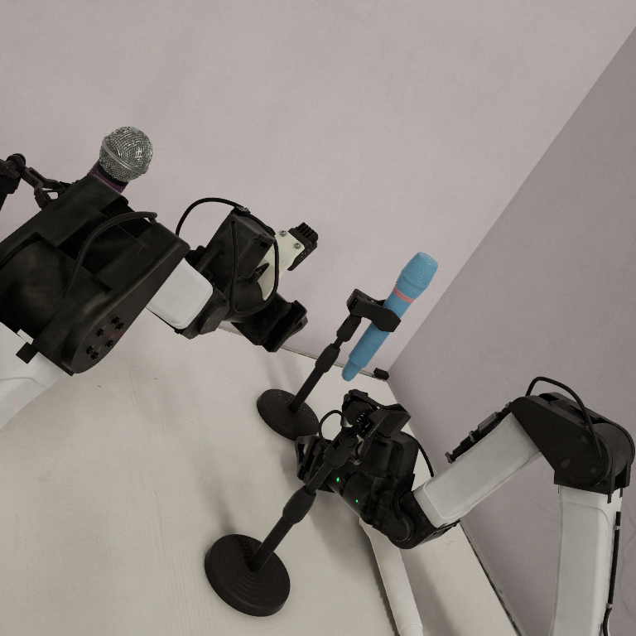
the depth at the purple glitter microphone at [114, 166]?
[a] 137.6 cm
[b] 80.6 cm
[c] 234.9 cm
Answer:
b
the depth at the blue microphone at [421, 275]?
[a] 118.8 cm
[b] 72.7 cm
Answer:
a
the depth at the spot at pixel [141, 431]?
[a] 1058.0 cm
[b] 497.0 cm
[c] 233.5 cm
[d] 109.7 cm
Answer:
d
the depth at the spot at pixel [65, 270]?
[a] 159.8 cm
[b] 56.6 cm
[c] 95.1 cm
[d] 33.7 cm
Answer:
b
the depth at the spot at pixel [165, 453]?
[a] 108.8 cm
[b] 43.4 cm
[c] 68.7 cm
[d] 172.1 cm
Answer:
a
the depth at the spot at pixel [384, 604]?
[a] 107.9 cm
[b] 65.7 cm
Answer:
a
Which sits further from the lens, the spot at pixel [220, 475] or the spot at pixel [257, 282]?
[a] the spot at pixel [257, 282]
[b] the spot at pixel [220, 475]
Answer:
b
